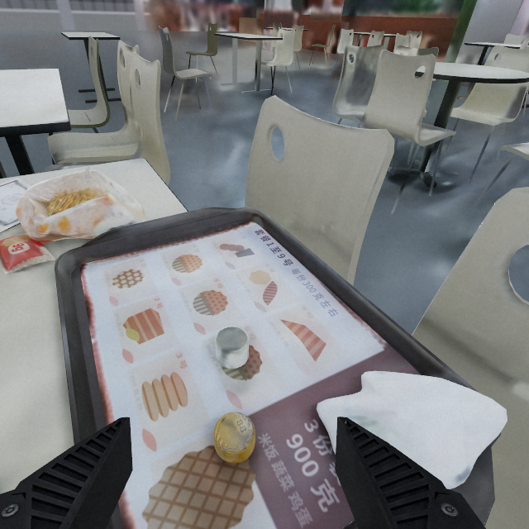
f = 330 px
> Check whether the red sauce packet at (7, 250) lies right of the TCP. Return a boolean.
false
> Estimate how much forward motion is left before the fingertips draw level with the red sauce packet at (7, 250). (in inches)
11.0 in
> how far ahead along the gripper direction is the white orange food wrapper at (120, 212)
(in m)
0.305 m
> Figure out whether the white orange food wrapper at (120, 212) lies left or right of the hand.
left
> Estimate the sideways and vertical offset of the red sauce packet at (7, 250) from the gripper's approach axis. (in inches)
left: 12.1 in, up: 2.3 in
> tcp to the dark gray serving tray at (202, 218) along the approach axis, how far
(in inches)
13.1 in
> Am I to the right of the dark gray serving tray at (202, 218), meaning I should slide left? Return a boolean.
true
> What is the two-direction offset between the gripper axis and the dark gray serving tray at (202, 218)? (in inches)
left: 2.2 in, up: 3.9 in
